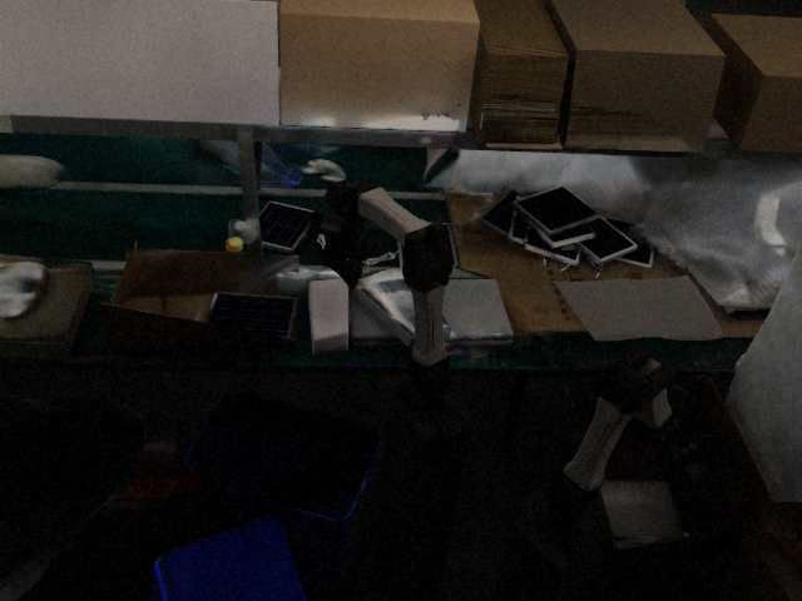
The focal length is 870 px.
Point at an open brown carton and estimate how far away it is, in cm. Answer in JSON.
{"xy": [158, 281], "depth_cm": 228.3}
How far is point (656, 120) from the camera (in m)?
2.181
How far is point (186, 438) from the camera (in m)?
2.886
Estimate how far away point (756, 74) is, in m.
2.164
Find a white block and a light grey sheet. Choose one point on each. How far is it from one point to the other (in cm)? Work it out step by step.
White block: at (335, 318), depth ~ 217.4 cm
Light grey sheet: at (629, 303), depth ~ 238.5 cm
Offset in the image plane ~ 79.5 cm
Depth offset = 238.5 - 217.4 = 21.1 cm
Distance = sqrt(offset in the image plane**2 + depth offset**2) = sqrt(79.5**2 + 21.1**2) = 82.3 cm
